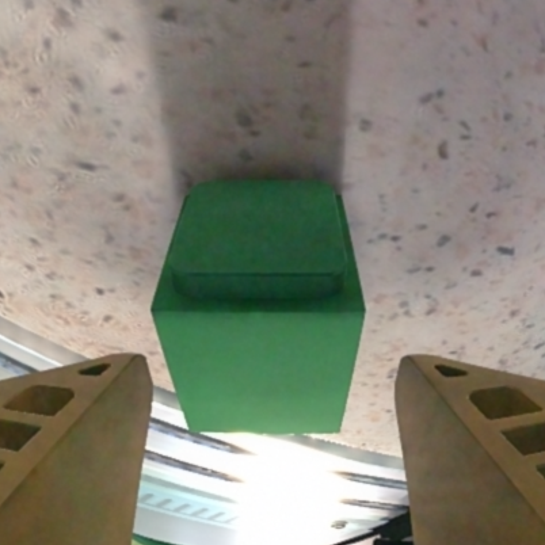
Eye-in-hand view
In camera coordinates, the green toy brick seen at <297, 316> has a depth of 0.064 meters.
The range from the camera to the spot at pixel <210, 412> is 0.083 meters.
Of the spot at pixel <286, 140> and the spot at pixel <107, 327>, the one nearer the lens is the spot at pixel <286, 140>.
In this image, the depth of the spot at pixel <284, 376> is roughly 0.074 meters.
